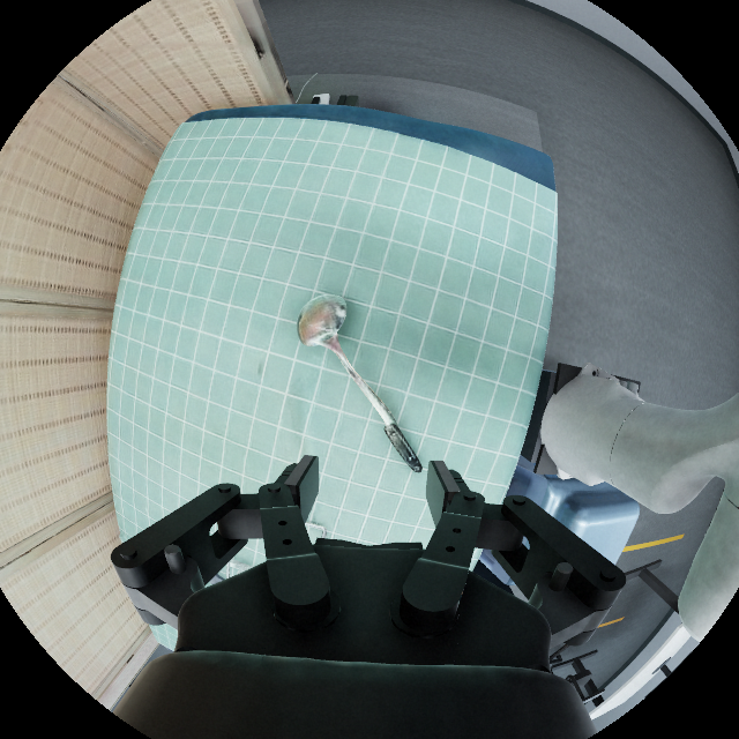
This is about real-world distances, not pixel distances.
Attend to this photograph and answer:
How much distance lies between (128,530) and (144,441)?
0.26 meters

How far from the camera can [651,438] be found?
189 mm

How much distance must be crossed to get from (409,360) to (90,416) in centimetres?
69.8

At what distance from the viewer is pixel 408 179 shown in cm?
35.8

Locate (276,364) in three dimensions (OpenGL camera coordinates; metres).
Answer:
(-0.124, 0.007, -0.381)

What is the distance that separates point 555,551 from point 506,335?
0.35 meters

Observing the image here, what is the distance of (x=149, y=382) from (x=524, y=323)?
0.58 metres

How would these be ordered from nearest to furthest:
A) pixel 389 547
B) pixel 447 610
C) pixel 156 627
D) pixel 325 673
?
1. pixel 325 673
2. pixel 447 610
3. pixel 389 547
4. pixel 156 627

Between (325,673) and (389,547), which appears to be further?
(389,547)

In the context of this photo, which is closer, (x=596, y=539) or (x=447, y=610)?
(x=447, y=610)

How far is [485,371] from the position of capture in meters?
0.38

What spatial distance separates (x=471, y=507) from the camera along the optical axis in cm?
9.1

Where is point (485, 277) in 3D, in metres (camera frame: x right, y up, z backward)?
(0.157, 0.125, -0.367)

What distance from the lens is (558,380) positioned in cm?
37.0

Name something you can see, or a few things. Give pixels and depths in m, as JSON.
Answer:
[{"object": "ladle", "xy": [322, 325], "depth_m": 0.322}]

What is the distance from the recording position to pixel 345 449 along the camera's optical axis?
0.39 meters

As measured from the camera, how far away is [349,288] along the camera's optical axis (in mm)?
372

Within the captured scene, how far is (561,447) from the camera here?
340 millimetres
